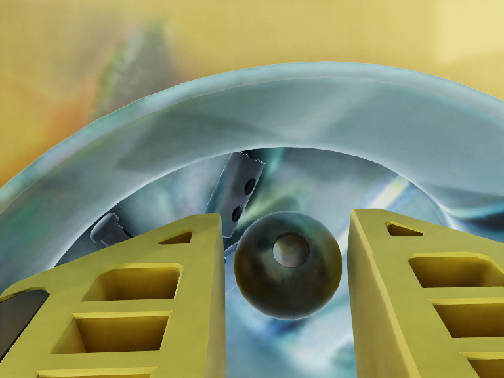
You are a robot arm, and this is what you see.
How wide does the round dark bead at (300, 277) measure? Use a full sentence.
The breadth of the round dark bead at (300, 277) is about 17mm.

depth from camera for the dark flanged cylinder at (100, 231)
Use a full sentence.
From the viewpoint of this photo, the dark flanged cylinder at (100, 231) is 125mm away.

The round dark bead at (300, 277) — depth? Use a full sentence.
The range from the camera to the round dark bead at (300, 277) is 91mm.

